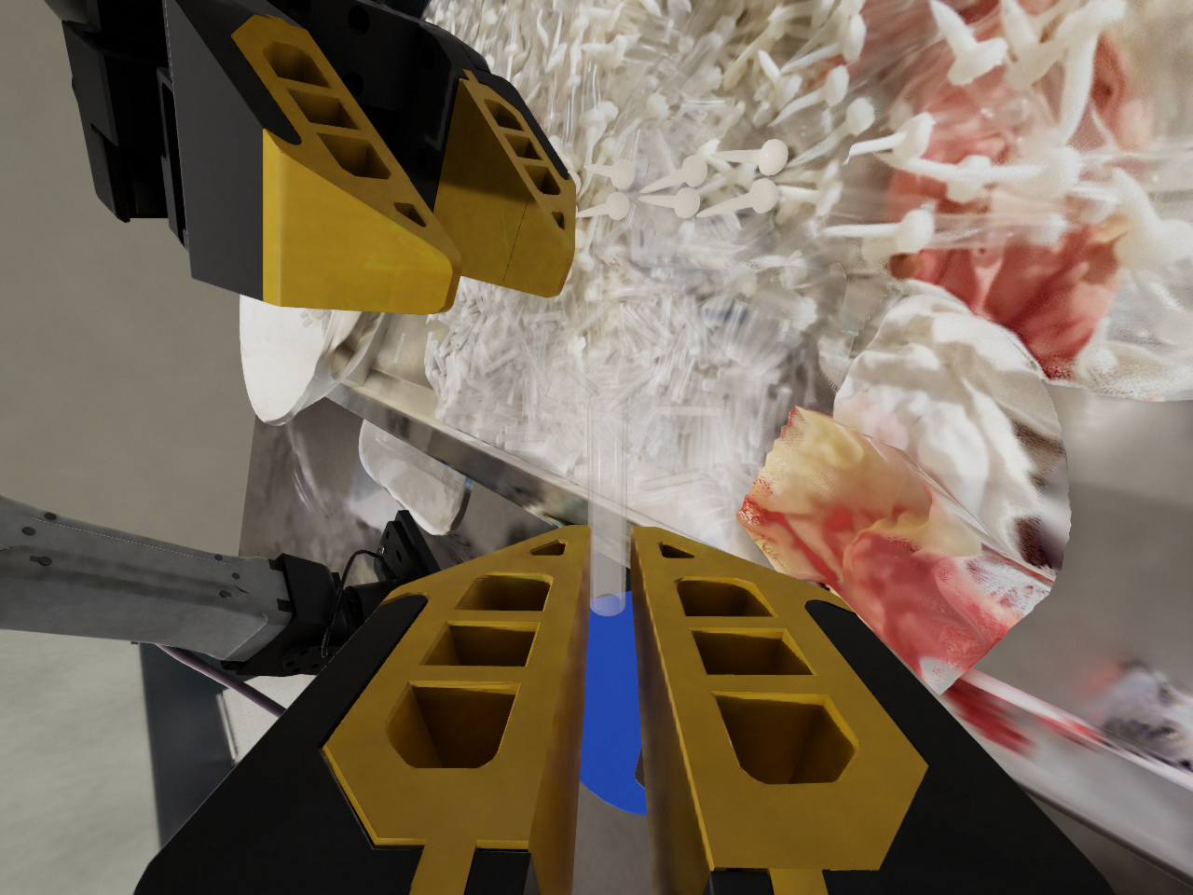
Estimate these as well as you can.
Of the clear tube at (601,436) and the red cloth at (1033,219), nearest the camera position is the clear tube.
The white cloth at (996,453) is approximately 56mm in width.
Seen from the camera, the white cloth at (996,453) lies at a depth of 174mm.
